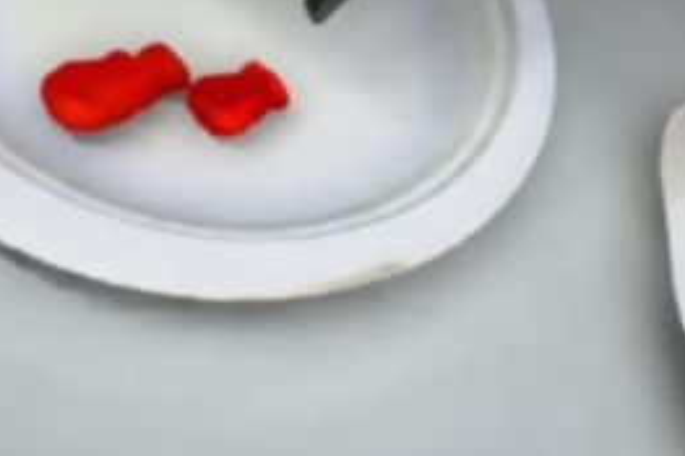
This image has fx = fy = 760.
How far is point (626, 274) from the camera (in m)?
0.175
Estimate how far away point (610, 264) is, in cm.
17.5
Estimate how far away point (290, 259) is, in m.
0.129
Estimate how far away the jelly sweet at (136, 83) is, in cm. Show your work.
Real size: about 2.8 cm
Endpoints: (44, 104), (190, 72)
Apparent size = sqrt((190 - 44)^2 + (104 - 72)^2) = 149 px
Distance from the camera = focal length * real size / apparent size = 760 * 2.8 / 149 = 14.3 cm
